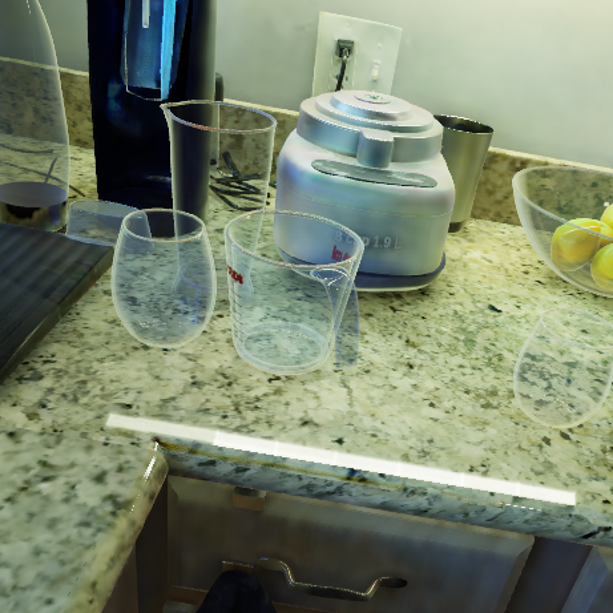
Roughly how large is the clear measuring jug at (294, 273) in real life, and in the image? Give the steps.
True size ≈ 15.1 cm
Opposite edges: (294, 211), (294, 374)
Apparent size = 374 − 211 = 163 px
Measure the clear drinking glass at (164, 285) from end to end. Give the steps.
True size ≈ 12.2 cm
Opposite edges: (164, 208), (164, 348)
Apparent size = 348 − 208 = 140 px
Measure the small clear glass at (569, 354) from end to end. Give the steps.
True size ≈ 10.7 cm
Opposite edges: (546, 425), (584, 311)
Apparent size = √((584 − 546)² + (425 − 311)²) = 120 px
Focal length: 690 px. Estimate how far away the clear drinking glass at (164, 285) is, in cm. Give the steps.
Depth = focal length × true size / apparent size = 690 × 12.2 / 140 = 60.1 cm
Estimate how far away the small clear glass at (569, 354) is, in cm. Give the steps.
Depth = focal length × true size / apparent size = 690 × 10.7 / 120 = 61.5 cm
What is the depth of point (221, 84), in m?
0.93
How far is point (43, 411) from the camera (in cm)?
51.9
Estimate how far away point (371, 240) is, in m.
0.73
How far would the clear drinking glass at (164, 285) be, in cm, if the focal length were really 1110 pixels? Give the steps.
Depth = focal length × true size / apparent size = 1110 × 12.2 / 140 = 96.7 cm
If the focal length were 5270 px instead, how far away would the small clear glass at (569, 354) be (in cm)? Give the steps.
Depth = focal length × true size / apparent size = 5270 × 10.7 / 120 = 469.9 cm
